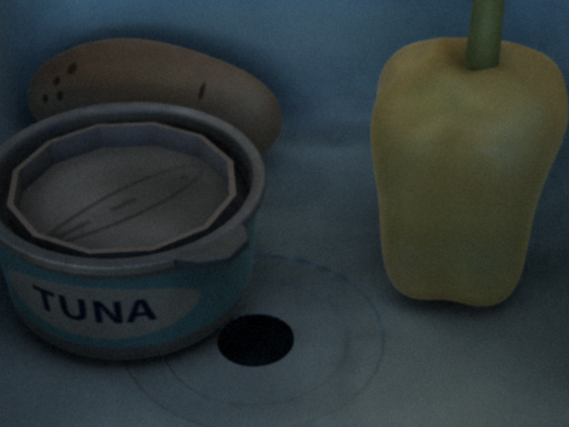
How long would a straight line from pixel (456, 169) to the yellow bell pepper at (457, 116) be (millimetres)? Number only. 11
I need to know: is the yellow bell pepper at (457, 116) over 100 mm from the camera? yes
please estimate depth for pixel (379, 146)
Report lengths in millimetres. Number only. 238
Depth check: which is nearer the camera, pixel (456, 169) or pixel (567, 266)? pixel (456, 169)
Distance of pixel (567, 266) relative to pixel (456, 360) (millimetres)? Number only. 43
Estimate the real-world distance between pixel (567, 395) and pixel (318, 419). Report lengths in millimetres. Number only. 56
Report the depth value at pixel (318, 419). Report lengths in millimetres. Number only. 239
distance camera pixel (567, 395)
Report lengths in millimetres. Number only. 245
